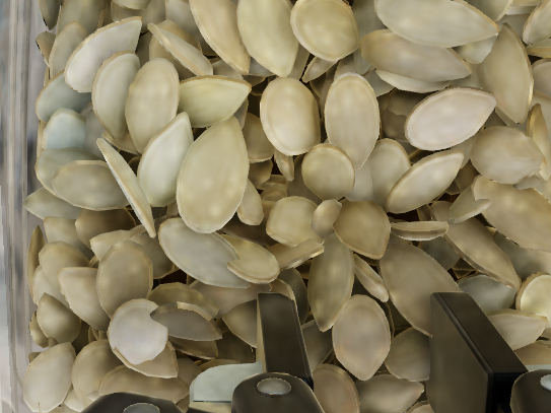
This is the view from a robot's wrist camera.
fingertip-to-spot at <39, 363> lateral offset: Left 0.062 metres
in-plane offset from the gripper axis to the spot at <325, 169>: Left 0.007 metres, up 0.031 metres
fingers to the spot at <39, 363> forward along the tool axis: 0.007 metres
